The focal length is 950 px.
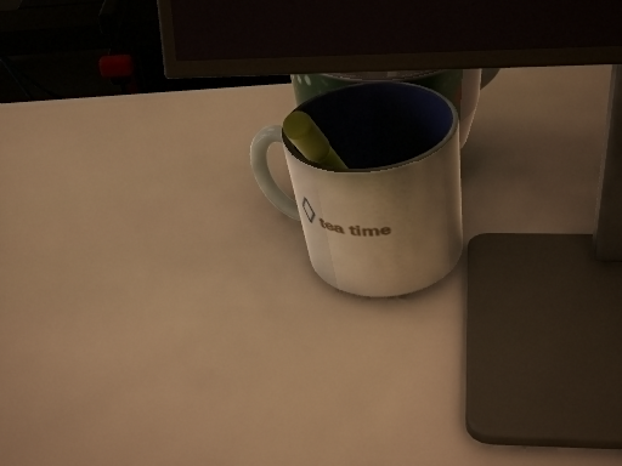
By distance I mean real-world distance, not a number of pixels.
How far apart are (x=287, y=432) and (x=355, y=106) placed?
212 millimetres

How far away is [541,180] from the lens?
25.77 inches

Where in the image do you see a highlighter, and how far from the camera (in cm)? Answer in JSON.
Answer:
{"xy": [310, 146], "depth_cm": 49.4}

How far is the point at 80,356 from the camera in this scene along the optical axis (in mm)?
548

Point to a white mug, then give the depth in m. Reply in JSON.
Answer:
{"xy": [413, 180], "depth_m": 0.516}

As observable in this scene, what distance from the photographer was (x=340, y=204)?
0.523m

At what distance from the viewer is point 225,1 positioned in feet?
1.265

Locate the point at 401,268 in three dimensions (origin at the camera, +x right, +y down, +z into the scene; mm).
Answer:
(53, 21, 551)

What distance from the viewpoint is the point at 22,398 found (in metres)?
0.524

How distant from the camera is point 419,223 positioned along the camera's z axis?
536mm

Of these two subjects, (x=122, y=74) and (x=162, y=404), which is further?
(x=122, y=74)

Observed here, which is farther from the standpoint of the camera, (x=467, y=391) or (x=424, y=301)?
(x=424, y=301)

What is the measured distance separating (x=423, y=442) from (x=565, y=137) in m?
0.308

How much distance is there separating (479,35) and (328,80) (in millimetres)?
230

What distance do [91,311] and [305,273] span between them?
133mm

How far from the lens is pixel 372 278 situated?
0.555 meters

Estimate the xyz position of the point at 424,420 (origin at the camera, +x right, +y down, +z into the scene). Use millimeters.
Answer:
(59, 97, 490)

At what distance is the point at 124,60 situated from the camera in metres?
1.060

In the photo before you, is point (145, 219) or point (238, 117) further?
point (238, 117)
